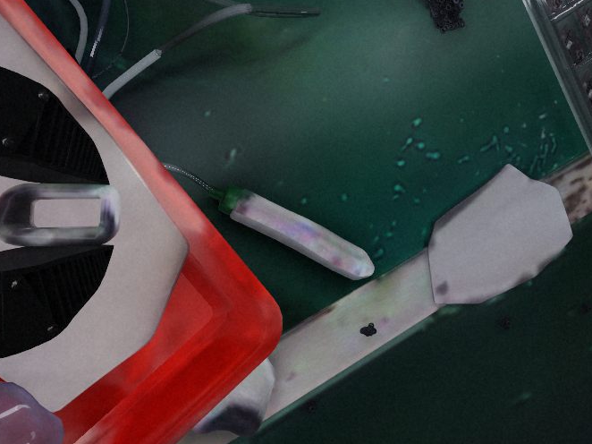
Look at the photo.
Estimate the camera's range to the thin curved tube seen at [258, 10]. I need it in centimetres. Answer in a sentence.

From where the picture was taken, the thin curved tube seen at [258, 10] is about 27.5 centimetres away.

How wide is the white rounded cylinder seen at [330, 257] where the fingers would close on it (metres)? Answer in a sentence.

Side to side, the width of the white rounded cylinder seen at [330, 257] is about 0.025 metres.

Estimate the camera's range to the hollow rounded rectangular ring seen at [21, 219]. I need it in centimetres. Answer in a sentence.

The range from the camera to the hollow rounded rectangular ring seen at [21, 219] is 16.6 centimetres.

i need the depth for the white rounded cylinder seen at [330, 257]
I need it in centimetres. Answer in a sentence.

In camera coordinates, the white rounded cylinder seen at [330, 257] has a depth of 33.5 centimetres.

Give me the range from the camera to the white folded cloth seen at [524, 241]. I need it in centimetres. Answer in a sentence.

The white folded cloth seen at [524, 241] appears at a camera distance of 39.9 centimetres.

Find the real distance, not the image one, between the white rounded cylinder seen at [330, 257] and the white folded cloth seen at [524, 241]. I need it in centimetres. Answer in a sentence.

The direct distance between the white rounded cylinder seen at [330, 257] and the white folded cloth seen at [524, 241] works out to 18.7 centimetres.

